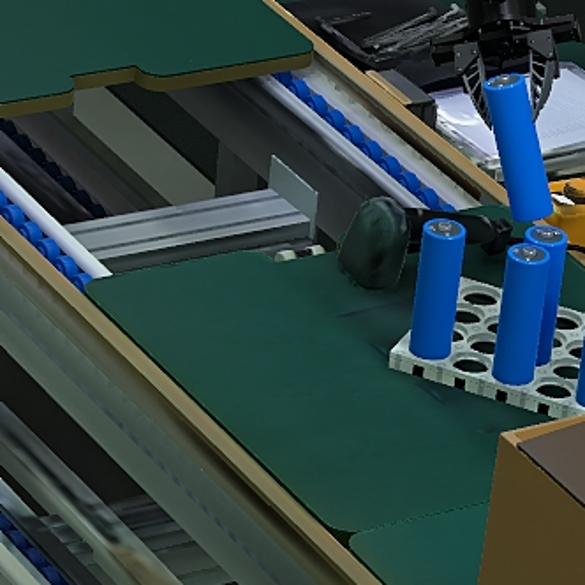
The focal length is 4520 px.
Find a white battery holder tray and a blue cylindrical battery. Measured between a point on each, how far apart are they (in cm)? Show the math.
White battery holder tray: at (407, 360), depth ~ 426.2 cm
Blue cylindrical battery: at (437, 286), depth ~ 422.2 cm
Gap in the image plane ~ 7.5 cm
Depth gap = 426.2 - 422.2 = 4.0 cm
Distance = sqrt(gap in the image plane**2 + depth gap**2) = sqrt(7.5**2 + 4.0**2) = 8.5 cm
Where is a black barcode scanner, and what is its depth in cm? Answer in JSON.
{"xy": [376, 265], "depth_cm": 438.5}
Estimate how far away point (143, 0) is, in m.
4.894
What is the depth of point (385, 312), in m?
4.364
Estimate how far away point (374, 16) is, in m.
5.007
